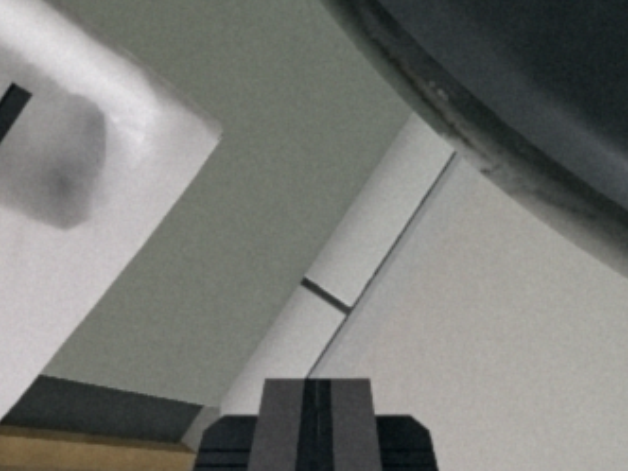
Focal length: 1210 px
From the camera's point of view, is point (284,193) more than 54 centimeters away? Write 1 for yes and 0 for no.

1

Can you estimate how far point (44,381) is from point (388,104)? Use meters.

0.271 meters

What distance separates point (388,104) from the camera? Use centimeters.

73.9 centimeters

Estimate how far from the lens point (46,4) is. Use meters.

0.210 meters

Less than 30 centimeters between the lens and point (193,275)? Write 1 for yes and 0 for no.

0

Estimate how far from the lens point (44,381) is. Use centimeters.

60.4 centimeters

